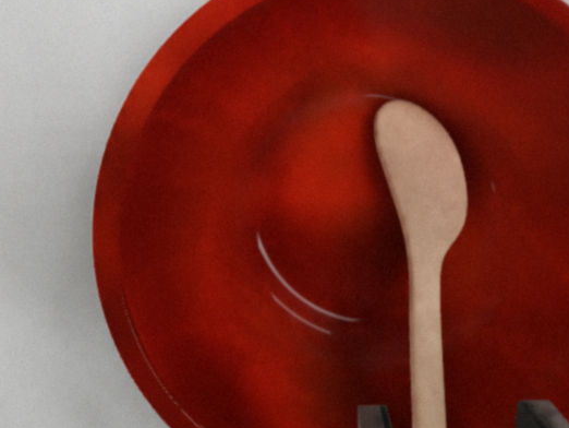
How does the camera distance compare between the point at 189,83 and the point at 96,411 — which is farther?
the point at 96,411

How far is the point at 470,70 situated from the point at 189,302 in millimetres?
114

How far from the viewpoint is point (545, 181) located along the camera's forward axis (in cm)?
23.9

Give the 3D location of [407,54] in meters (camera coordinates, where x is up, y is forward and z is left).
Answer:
(0.050, 0.235, -0.038)

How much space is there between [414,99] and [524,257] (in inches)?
2.50

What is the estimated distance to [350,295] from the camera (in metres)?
0.263

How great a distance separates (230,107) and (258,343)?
7.9 cm

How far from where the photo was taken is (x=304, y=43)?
22.6 cm

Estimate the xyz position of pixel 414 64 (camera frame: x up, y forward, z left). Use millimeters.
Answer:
(47, 239, -41)

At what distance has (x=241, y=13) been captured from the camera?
19.9cm

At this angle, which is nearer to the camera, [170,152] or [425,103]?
[170,152]

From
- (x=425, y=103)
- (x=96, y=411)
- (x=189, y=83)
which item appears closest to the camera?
(x=189, y=83)

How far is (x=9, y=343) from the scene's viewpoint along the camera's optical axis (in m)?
0.271

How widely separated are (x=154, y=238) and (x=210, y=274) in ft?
0.097

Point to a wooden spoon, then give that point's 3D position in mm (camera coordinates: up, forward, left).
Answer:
[414,190], at (7, 238, -41)

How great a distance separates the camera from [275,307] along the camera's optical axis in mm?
260

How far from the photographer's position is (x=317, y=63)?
0.237 meters

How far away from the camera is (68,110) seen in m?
0.257
